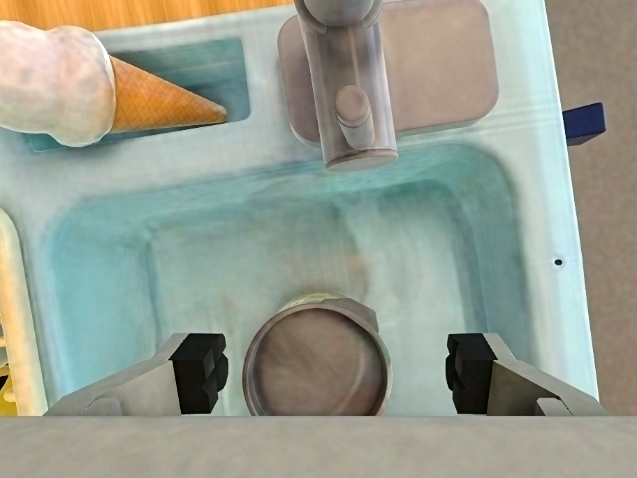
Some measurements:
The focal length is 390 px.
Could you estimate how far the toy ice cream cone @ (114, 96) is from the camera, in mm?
148

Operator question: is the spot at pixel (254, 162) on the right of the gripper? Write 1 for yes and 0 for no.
0

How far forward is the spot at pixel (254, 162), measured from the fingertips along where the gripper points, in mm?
62

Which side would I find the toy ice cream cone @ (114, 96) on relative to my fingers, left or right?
left

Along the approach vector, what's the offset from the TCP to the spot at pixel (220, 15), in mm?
79

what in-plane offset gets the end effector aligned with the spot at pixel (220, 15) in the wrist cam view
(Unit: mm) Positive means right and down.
(-51, -113)

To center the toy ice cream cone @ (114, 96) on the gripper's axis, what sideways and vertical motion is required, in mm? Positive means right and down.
(-85, -79)

